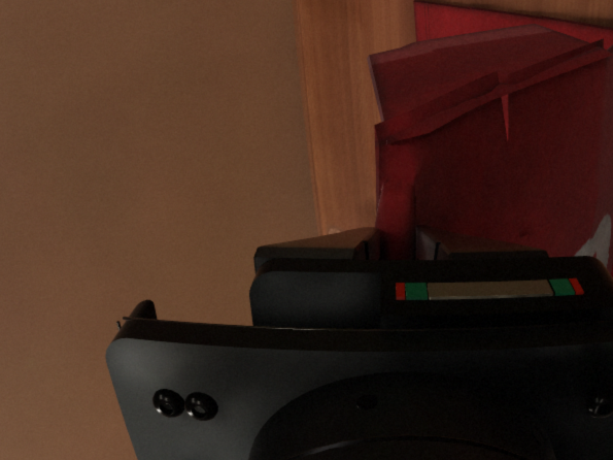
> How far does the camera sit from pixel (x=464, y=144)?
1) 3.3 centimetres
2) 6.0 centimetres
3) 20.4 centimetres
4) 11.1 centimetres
3
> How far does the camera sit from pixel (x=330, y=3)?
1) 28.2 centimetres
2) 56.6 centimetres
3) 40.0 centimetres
2
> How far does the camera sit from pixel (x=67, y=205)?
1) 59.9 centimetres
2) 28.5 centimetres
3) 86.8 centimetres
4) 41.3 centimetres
1
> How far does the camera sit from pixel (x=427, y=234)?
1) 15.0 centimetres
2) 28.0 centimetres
1
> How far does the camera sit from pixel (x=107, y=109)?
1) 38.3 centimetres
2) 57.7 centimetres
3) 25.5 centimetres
2
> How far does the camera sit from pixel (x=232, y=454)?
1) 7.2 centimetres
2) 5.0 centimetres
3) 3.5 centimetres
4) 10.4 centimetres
4
